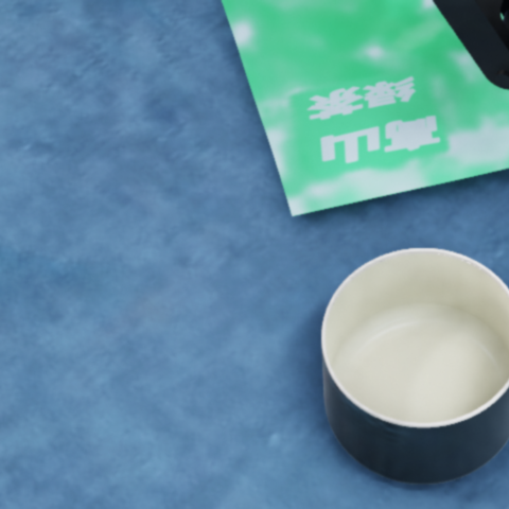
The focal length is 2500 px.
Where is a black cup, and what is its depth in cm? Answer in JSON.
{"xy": [428, 314], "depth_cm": 73.7}
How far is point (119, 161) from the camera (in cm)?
77.4
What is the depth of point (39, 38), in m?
0.80
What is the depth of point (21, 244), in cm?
75.9
